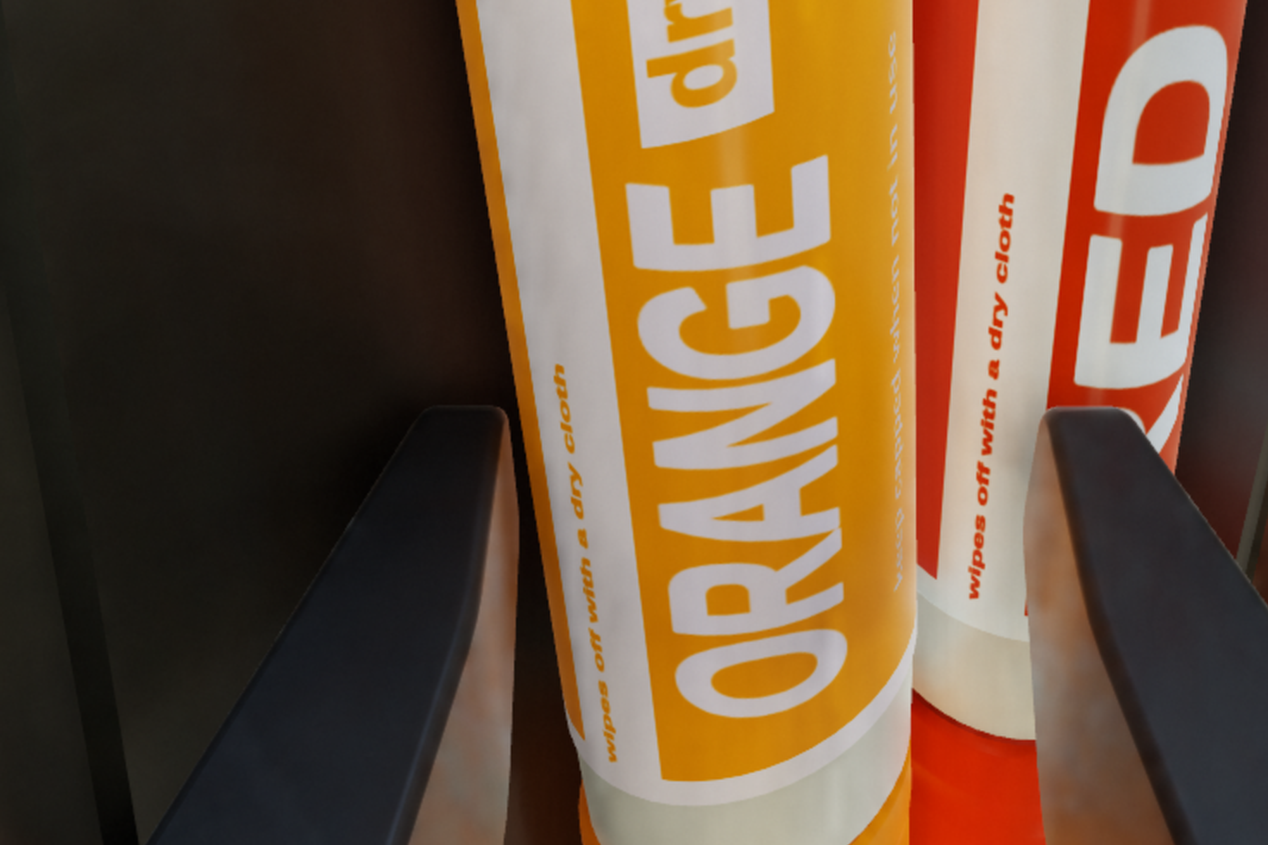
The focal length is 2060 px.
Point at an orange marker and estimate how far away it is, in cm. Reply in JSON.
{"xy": [759, 56], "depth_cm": 8.2}
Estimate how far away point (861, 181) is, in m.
0.089
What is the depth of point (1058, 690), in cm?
9.6
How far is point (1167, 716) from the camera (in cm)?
8.3
